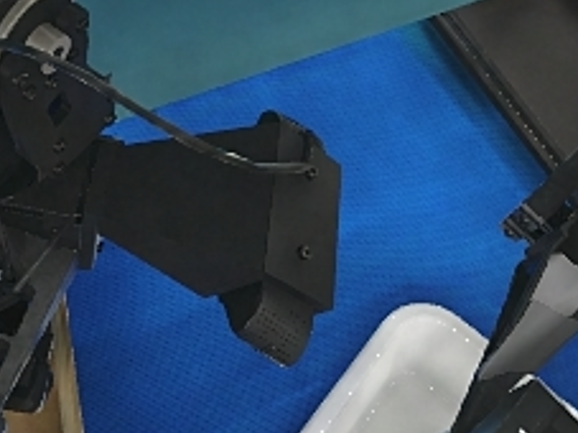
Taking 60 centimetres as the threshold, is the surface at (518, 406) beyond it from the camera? no
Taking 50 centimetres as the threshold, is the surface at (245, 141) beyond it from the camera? no
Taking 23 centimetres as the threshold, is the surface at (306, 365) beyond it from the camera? yes
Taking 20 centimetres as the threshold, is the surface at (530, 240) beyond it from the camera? yes
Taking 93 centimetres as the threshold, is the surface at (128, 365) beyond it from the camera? no
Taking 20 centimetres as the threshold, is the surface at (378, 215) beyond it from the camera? yes
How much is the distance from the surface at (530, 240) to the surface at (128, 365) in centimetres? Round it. 22 centimetres
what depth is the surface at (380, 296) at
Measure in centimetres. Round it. 48 centimetres
